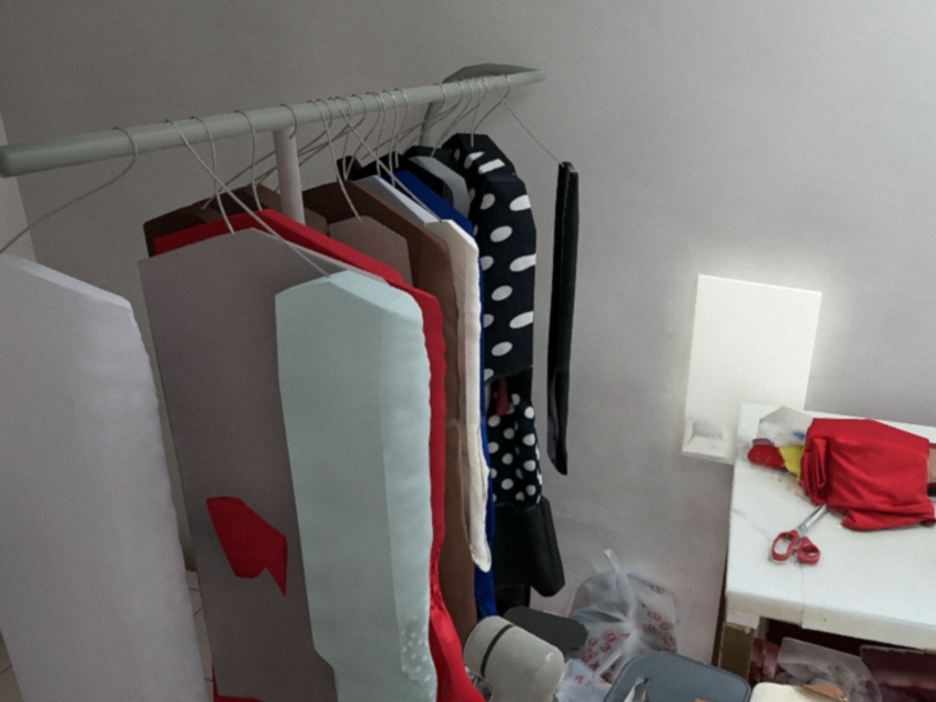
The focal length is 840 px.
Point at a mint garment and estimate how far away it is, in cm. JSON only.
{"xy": [383, 368], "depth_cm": 86.2}
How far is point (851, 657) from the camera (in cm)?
160.7
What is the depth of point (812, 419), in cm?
175.7
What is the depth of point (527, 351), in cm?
166.1
